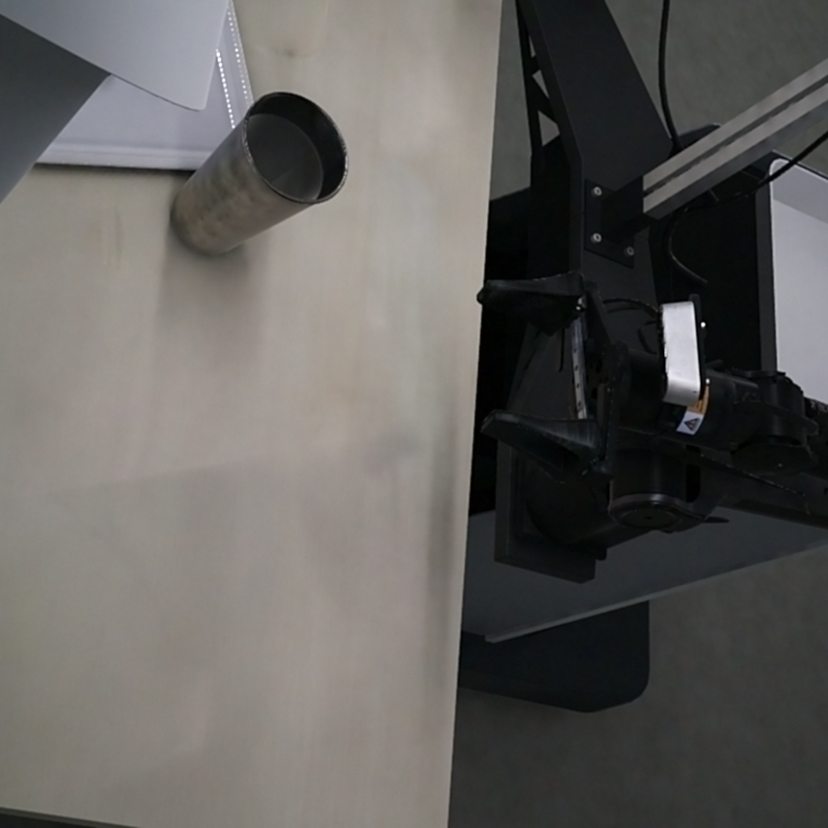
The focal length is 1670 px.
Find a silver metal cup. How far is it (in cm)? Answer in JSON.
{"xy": [290, 156], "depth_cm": 127.5}
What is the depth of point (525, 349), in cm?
153.9
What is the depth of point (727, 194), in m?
1.74
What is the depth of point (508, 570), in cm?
192.8
